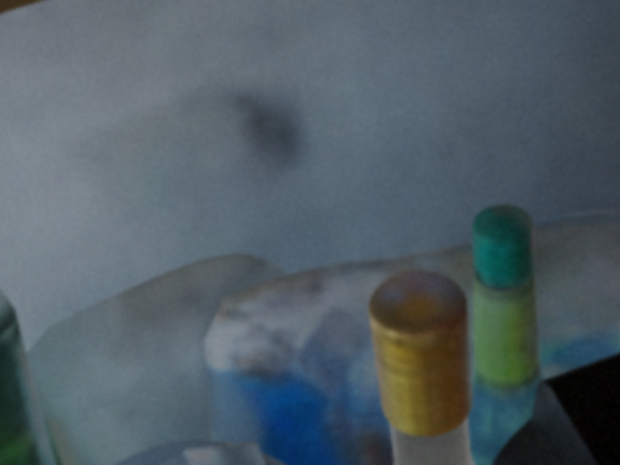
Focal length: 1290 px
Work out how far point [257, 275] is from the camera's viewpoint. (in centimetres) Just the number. 51.7
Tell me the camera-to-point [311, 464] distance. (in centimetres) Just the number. 53.6
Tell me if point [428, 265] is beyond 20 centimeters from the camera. Yes
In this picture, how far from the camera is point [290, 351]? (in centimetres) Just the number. 50.1
